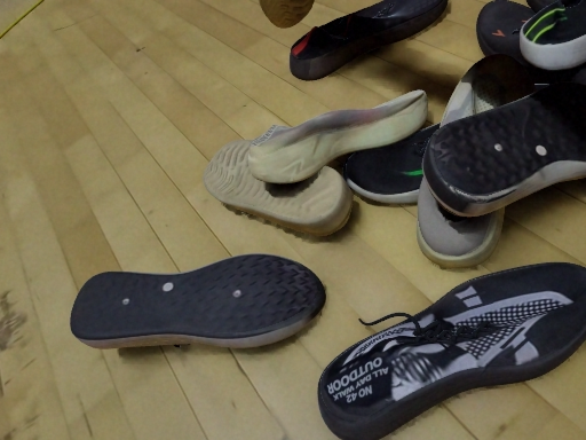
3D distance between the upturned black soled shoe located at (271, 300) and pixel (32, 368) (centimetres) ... 32
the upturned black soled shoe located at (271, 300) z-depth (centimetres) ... 47
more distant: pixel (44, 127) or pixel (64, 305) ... pixel (44, 127)
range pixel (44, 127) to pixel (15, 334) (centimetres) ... 49
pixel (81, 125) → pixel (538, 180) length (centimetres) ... 80
